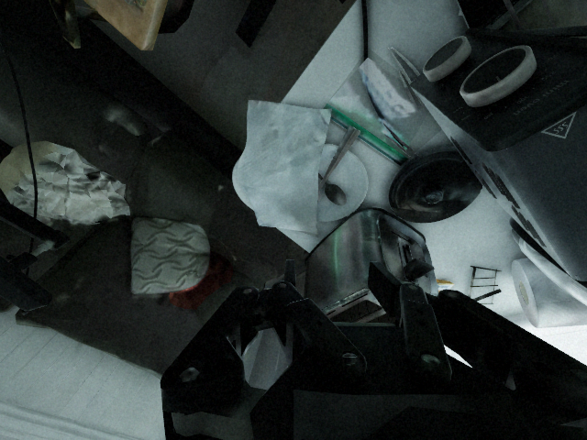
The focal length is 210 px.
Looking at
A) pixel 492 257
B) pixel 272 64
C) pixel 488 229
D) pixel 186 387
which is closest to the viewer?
pixel 186 387

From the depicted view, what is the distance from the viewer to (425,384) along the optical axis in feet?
0.206

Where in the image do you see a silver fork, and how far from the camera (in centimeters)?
[352,131], 33.4 centimeters

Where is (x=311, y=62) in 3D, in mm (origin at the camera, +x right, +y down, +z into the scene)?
(27, -229, 306)

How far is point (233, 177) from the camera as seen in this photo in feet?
1.501

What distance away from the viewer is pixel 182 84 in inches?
41.96

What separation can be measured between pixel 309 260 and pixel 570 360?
17.77 inches

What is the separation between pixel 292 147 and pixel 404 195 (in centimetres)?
22.2

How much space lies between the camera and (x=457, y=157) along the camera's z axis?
1.085 ft

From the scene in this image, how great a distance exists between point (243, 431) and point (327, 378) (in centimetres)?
2.8

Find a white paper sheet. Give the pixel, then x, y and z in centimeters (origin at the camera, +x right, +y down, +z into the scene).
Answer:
[282, 159], at (-1.9, -10.9, 37.5)

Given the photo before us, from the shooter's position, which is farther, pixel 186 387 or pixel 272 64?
pixel 272 64

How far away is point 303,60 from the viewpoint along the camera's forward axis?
90.9 centimetres

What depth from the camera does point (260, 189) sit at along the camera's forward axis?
0.430 meters

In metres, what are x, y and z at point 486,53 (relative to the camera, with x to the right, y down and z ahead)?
(0.185, -0.160, 0.200)

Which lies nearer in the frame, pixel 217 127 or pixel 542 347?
pixel 542 347

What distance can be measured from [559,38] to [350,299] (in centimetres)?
33.0

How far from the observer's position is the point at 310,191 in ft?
1.287

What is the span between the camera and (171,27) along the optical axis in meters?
0.416

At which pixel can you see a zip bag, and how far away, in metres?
(401, 115), 0.314 metres
